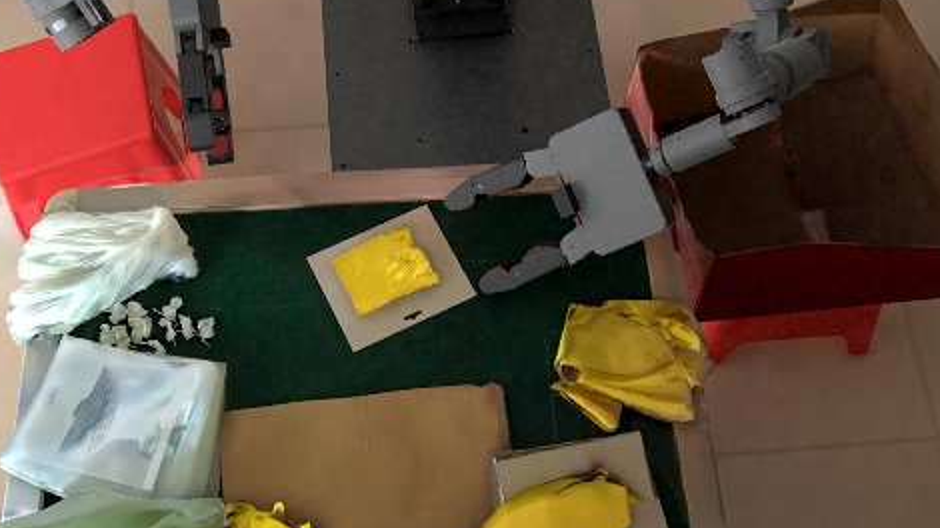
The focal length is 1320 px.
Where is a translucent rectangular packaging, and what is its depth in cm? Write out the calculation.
Location: (121, 411)
Edges: (38, 394), (171, 430)
Apparent span = √((171 - 38)² + (430 - 394)²) = 138 px
True span ≈ 19.1 cm
Distance = focal length · true span / apparent span = 1320 · 19.1 / 138 = 182.7 cm
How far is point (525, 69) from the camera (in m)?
2.458
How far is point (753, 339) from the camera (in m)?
2.550
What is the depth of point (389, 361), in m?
1.859
